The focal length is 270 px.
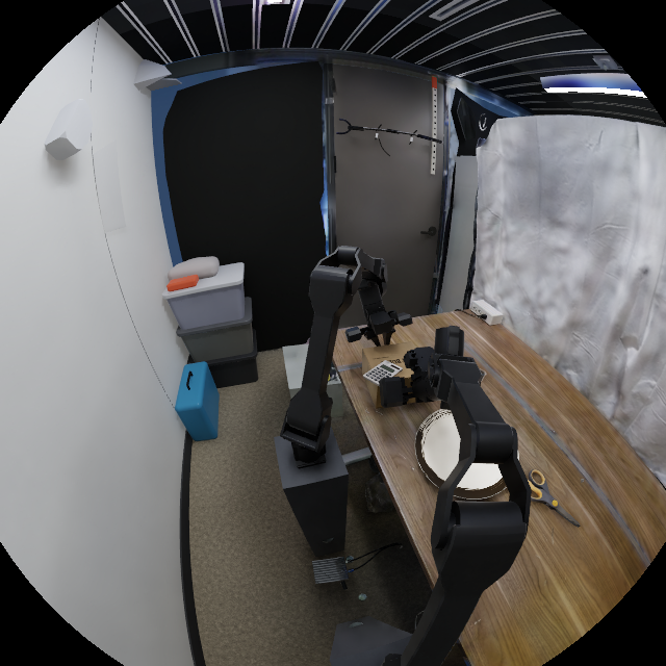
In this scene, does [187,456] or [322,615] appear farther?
[187,456]

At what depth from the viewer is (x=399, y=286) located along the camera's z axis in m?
2.373

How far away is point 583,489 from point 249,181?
7.125ft

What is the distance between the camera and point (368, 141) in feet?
5.338

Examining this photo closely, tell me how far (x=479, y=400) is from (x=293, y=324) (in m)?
2.042

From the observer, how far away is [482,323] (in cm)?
99.9

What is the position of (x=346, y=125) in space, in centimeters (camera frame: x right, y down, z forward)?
(9.2, -147.2, 152.7)

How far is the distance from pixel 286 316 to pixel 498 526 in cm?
212.6

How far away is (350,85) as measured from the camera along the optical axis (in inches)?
53.34

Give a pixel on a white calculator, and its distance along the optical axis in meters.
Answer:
(389, 367), 0.638 meters

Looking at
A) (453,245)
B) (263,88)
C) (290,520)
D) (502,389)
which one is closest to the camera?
(502,389)

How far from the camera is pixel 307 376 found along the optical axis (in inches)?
19.28

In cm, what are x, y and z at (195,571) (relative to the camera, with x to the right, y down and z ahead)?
(-66.3, 114.9, 81.8)

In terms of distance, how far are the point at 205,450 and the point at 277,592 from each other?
0.965 m

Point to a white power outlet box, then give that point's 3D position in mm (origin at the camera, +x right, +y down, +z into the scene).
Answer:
(495, 315), at (657, -69, 955)

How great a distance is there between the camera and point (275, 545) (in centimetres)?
99.7

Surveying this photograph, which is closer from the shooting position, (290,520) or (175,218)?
(290,520)

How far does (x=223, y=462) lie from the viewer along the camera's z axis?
1.396 meters

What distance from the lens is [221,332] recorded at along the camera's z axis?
1683 millimetres
